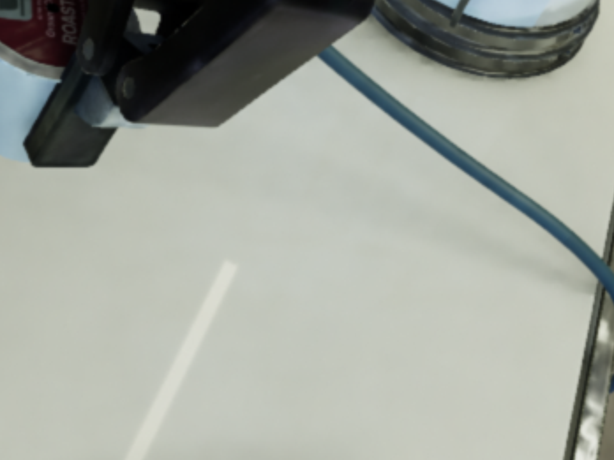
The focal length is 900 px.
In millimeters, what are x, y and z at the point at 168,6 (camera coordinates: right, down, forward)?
(-35, -56, 228)

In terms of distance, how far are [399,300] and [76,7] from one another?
0.273m

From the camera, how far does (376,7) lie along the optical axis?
23.42 inches

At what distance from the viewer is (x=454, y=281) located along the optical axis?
1.618ft

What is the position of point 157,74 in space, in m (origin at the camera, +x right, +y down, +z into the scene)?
(-0.033, -0.034, 0.198)

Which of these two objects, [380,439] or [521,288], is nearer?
[380,439]

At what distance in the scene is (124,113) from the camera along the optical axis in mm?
207

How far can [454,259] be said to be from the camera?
1.645 ft

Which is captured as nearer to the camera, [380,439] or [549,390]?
[380,439]

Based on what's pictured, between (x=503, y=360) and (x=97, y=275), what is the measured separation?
0.692ft

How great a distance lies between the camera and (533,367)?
475mm

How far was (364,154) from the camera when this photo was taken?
1.735ft

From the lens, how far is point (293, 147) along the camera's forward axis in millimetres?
518

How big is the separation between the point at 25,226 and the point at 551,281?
0.284 meters

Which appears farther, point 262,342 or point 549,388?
point 549,388

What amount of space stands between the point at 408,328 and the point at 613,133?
217 millimetres

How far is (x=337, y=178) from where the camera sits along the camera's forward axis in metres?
0.513

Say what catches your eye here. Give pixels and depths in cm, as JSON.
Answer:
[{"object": "blue cord", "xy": [334, 62], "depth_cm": 44.5}]
